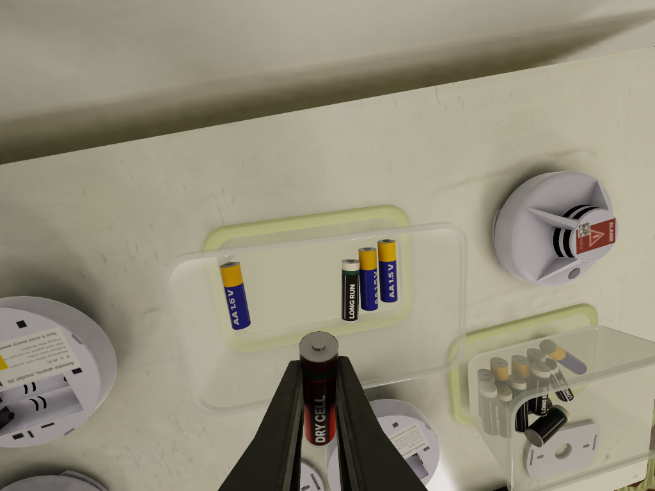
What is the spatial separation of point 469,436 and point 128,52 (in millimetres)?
419

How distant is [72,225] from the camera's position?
6.79 inches

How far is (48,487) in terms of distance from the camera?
19.3 centimetres

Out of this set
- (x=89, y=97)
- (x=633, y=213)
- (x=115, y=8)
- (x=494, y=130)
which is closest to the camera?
(x=115, y=8)

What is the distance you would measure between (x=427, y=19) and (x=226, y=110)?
17.8 centimetres

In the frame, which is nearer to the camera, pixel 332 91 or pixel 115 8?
pixel 115 8

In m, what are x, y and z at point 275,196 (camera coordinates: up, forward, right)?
(0.037, 0.188, -0.039)

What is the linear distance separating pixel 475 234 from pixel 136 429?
334 mm

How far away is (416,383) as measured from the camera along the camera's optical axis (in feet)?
0.79

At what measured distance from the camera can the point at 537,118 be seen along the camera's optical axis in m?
0.20

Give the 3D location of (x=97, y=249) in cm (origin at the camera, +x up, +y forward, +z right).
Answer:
(-0.3, 17.8, -16.5)

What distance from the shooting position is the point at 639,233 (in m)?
0.24

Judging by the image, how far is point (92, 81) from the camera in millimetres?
148

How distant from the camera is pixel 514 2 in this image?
15.8cm

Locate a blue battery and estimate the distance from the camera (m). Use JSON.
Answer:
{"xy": [236, 310], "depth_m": 0.182}

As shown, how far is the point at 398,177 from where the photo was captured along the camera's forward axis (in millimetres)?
198

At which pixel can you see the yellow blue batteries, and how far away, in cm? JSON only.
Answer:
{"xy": [367, 282], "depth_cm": 19.2}

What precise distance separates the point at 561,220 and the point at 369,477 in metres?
0.22

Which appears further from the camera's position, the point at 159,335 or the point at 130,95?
the point at 159,335
